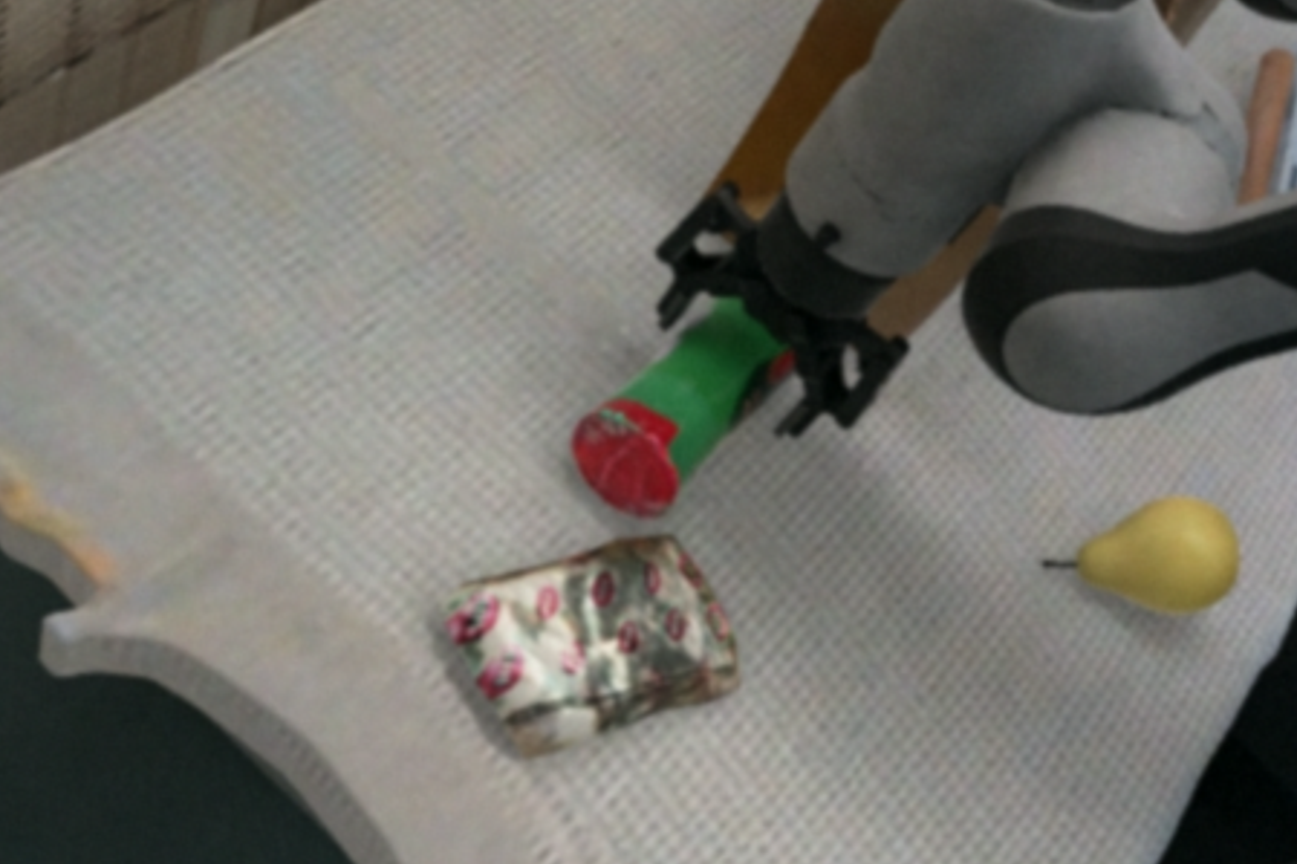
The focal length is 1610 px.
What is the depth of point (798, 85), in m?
0.93
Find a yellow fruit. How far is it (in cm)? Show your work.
Location: (1171, 559)
Edge pixels: (1129, 597), (1169, 497)
Size in pixels = √((1169 - 1129)² + (597 - 497)²) = 108 px
Physical size ≈ 6.6 cm
Depth = focal length × physical size / size in pixels = 1610 × 6.6 / 108 = 98.4 cm
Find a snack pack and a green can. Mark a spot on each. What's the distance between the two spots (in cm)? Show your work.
Snack pack: at (564, 668), depth ≈ 82.3 cm
Green can: at (651, 417), depth ≈ 87.0 cm
Difference across the image ≈ 14.0 cm
Depth difference = 87.0 - 82.3 = 4.7 cm
Total distance = √(difference across the image² + depth difference²) = √(14.0² + 4.7²) = 14.8 cm
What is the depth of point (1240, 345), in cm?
64.8
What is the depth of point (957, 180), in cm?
73.7
